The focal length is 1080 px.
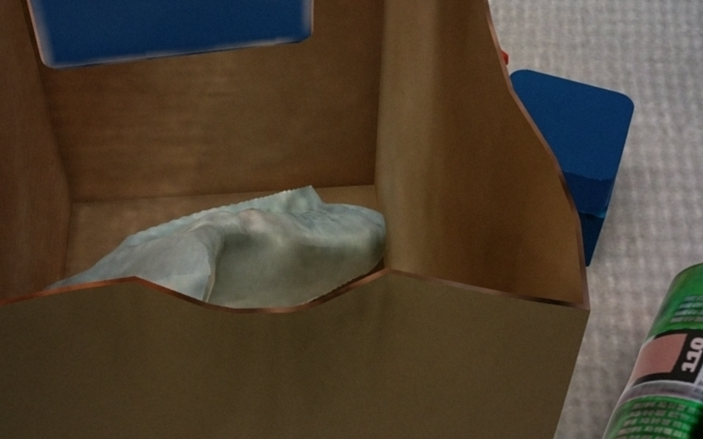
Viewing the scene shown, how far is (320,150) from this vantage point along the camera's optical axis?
1.759ft

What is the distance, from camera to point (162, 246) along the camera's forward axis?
409mm

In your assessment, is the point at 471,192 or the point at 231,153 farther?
the point at 231,153

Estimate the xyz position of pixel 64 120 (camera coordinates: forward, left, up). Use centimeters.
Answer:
(50.3, 13.4, 4.6)

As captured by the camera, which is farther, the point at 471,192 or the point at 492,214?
the point at 471,192

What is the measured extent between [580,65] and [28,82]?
1.062 feet

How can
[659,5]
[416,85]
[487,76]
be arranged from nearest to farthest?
[487,76] → [416,85] → [659,5]

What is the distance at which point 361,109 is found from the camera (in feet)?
1.694

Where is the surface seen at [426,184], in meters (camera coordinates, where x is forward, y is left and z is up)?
(0.344, -0.024, 0.011)

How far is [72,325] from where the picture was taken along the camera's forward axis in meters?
0.176

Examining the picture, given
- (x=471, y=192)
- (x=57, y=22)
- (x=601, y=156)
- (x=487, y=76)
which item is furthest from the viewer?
(x=601, y=156)

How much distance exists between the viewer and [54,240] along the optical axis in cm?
49.6

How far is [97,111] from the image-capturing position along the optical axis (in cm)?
50.0

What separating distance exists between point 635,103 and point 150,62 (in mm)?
282

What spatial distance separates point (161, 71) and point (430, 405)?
1.045 ft

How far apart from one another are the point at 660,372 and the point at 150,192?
26.5 cm

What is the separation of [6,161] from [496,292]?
275mm

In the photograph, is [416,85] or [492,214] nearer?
[492,214]

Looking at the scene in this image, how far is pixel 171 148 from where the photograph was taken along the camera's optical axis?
1.719 feet

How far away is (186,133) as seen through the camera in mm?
516

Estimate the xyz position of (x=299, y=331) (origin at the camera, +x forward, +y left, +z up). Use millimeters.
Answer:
(174, 8, -18)

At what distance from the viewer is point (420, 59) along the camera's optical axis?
346 mm

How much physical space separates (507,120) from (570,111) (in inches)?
12.57
